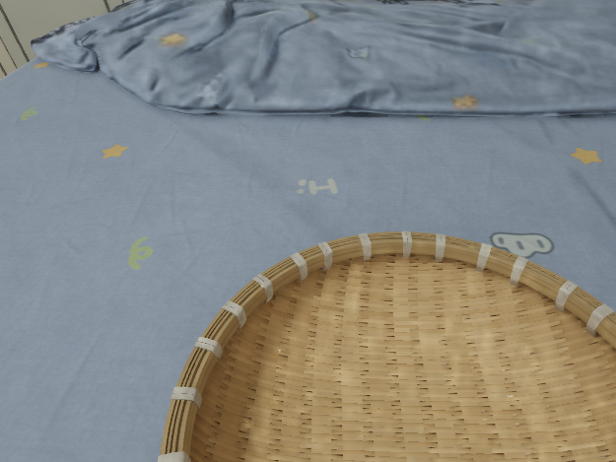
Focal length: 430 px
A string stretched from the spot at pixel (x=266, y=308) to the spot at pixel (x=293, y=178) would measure 24 centimetres.
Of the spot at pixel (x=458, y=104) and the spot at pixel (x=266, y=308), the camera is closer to the spot at pixel (x=266, y=308).
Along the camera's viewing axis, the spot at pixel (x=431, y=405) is 29 centimetres out.
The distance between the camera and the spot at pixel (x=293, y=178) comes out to 51 centimetres.
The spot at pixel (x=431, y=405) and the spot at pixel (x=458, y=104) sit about 44 centimetres from each other.
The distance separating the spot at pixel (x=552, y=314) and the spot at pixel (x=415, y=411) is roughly 12 centimetres.
